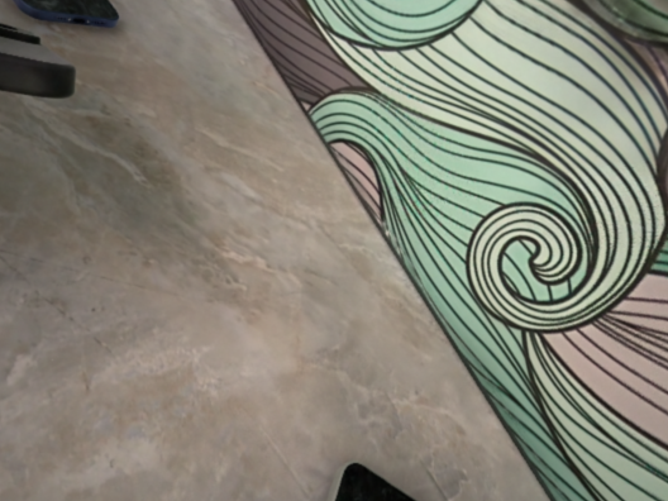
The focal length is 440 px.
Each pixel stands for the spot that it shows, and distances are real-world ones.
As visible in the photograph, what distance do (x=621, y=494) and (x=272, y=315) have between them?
303mm

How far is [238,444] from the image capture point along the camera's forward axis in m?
0.22

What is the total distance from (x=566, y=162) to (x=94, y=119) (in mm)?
340

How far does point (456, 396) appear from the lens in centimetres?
33.6

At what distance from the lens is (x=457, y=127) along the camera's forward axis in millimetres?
399

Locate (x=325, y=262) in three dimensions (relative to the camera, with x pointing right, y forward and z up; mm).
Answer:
(-6, 340, -10)

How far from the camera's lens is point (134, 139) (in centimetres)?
30.1

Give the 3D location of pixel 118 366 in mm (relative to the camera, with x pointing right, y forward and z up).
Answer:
(-103, 208, -56)

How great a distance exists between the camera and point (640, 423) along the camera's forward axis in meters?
0.32

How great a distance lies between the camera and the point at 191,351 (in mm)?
234

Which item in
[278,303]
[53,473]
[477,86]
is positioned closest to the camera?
[53,473]

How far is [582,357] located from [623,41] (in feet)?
0.76

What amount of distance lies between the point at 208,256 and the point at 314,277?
81 mm

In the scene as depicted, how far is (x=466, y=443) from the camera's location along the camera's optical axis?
0.31 m

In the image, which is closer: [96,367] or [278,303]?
[96,367]

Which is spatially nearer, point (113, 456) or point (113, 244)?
point (113, 456)

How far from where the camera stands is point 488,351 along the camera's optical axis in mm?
397
